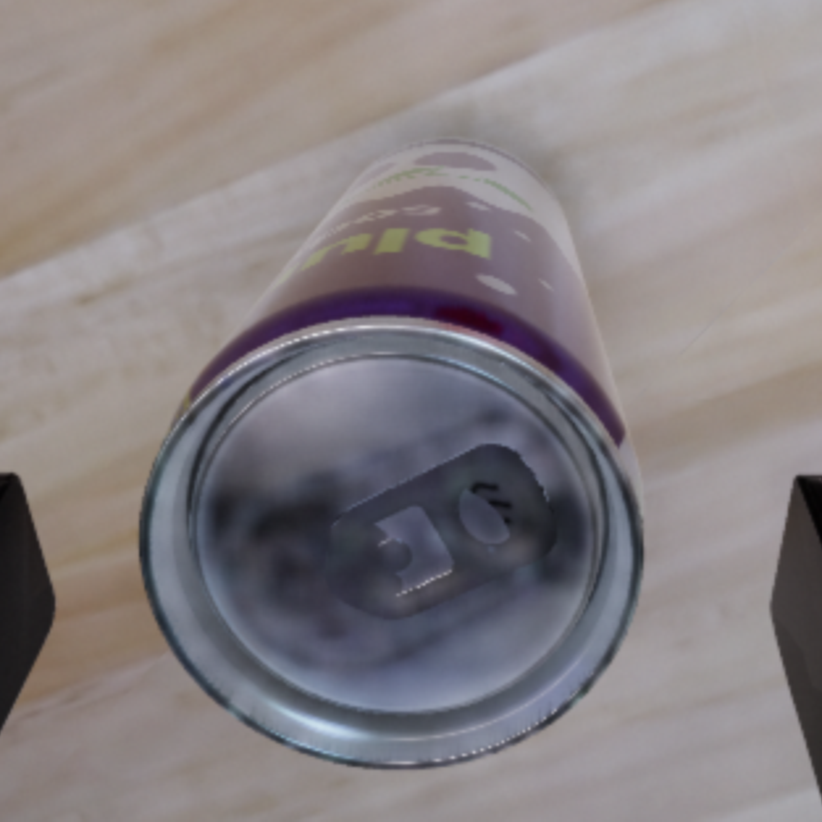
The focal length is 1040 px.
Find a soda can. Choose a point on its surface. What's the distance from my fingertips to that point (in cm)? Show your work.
Where the fingertips would meet: at (416, 471), depth ≈ 13.0 cm
Soda can: at (387, 395), depth ≈ 10.2 cm
Ahead = object depth − fingertip depth = 10.2 − 13.0 = -2.8 cm
Right of the fingertips ≈ -0.1 cm
Down from the fingertips ≈ -1.1 cm
Straight-line distance = √(ahead² + right² + down²) = √((-2.8)² + (-0.1)² + (-1.1)²) = 3.0 cm
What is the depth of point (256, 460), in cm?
10.5
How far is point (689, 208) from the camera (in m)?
0.229
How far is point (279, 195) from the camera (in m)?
0.228
